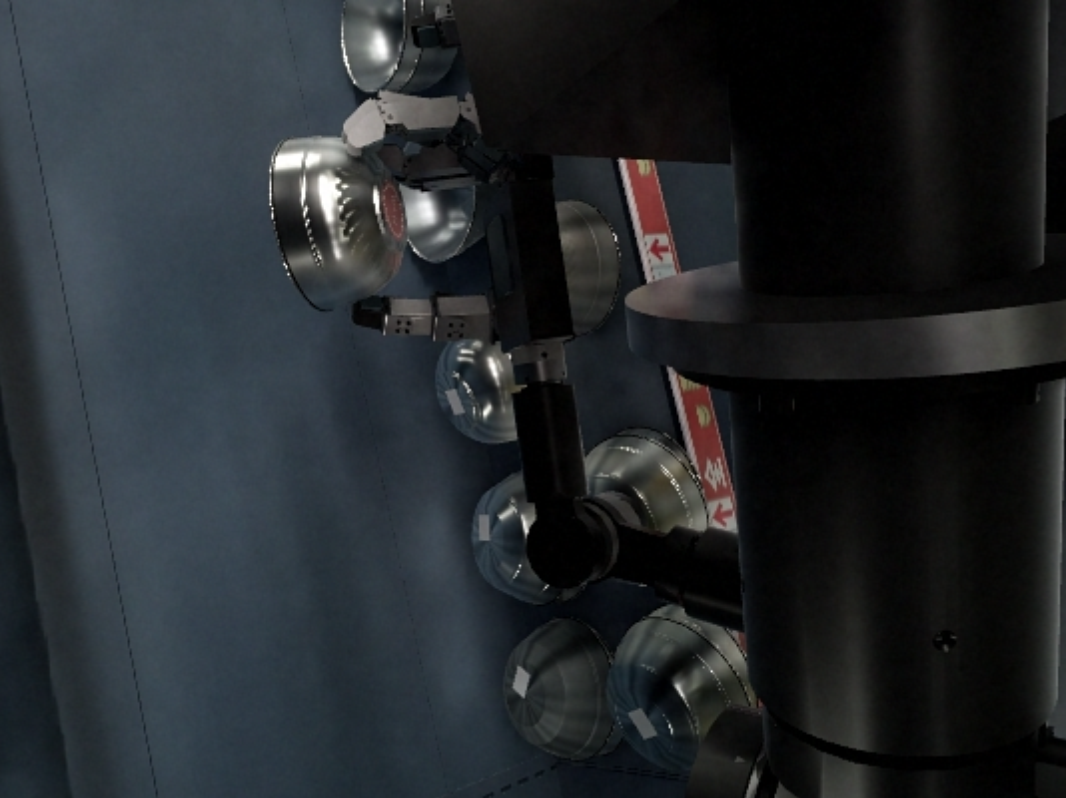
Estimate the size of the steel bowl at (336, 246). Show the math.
Actual span ≈ 12.9 cm
Edges: (325, 138), (353, 302)
Span in pixels = √((353 - 325)² + (302 - 138)²) = 166 px
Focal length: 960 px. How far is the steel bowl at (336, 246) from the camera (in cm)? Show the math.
Depth = focal length · actual span / span in pixels = 960 · 12.9 / 166 = 74.6 cm
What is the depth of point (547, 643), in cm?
104.2
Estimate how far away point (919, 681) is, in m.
0.293
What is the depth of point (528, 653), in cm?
104.9
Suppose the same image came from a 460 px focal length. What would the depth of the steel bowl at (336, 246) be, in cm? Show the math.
Depth = focal length · actual span / span in pixels = 460 · 12.9 / 166 = 35.7 cm
